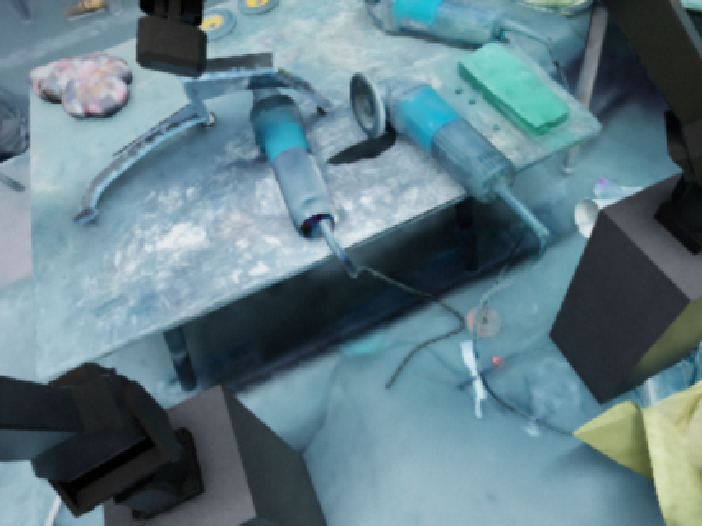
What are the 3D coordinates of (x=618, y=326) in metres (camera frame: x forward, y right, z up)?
(0.646, 0.355, -0.084)

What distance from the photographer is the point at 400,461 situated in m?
0.814

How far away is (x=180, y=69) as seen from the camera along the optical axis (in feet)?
1.562

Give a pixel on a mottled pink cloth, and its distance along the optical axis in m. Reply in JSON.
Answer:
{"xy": [96, 81], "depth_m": 0.817}

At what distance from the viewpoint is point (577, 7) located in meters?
1.261

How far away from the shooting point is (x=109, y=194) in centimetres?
72.1

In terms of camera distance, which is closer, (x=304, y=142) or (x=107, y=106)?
(x=304, y=142)

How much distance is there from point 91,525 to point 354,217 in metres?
0.712

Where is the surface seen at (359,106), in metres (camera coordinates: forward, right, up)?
(0.702, 0.012, 0.224)

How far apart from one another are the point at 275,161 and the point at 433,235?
0.492 m

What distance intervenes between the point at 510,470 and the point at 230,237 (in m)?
0.562

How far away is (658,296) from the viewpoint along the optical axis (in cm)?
54.6

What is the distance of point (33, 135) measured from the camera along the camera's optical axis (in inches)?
32.89

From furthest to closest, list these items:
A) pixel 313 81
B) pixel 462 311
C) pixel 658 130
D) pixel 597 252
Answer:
pixel 658 130 → pixel 462 311 → pixel 313 81 → pixel 597 252

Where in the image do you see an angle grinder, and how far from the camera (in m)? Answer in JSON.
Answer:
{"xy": [451, 130], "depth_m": 0.596}

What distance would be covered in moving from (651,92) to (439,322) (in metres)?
0.765

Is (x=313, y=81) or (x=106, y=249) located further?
(x=313, y=81)

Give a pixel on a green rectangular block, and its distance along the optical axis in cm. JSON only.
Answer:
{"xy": [477, 69], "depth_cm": 69.8}

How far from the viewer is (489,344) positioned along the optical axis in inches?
35.06

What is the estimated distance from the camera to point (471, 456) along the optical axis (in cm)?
79.7
